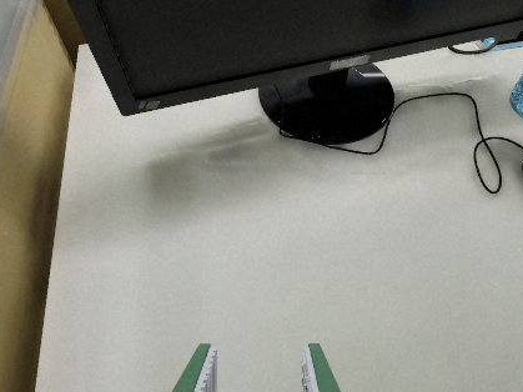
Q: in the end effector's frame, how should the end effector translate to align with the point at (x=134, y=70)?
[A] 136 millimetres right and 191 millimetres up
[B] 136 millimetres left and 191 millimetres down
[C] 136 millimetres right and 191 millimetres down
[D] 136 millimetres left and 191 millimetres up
[D] 136 millimetres left and 191 millimetres up
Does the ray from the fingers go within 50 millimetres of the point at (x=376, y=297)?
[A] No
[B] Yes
[A] No
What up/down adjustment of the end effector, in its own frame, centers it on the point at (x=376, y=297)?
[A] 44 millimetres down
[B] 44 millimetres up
[A] 44 millimetres down
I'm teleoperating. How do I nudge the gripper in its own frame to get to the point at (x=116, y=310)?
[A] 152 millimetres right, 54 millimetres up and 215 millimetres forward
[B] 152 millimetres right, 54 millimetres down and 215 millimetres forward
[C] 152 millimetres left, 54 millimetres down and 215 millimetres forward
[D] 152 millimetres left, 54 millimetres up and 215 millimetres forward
[C] 152 millimetres left, 54 millimetres down and 215 millimetres forward
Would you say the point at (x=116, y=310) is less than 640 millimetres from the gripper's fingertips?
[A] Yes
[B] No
[A] Yes
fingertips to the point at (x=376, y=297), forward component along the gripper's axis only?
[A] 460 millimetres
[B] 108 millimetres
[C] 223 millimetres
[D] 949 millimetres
[C] 223 millimetres
